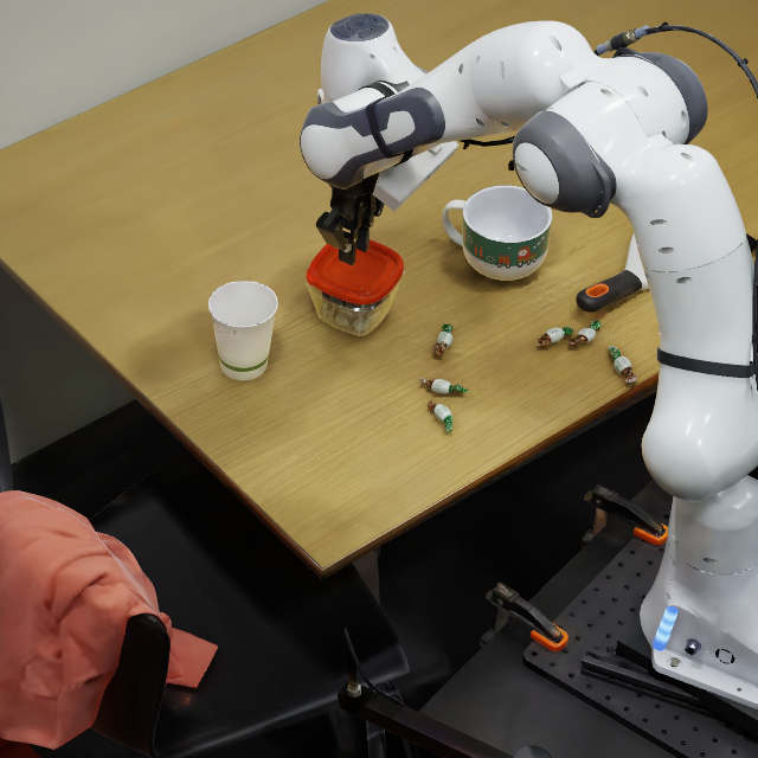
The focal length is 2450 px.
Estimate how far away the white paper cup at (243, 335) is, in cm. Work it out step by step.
Real size ≈ 12.8 cm
Edges: (243, 280), (243, 380)
Apparent size = 380 - 280 = 100 px
Distance = focal length * real size / apparent size = 2450 * 12.8 / 100 = 313.6 cm
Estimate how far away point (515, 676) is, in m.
2.80
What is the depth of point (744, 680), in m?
2.72
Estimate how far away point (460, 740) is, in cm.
231.0
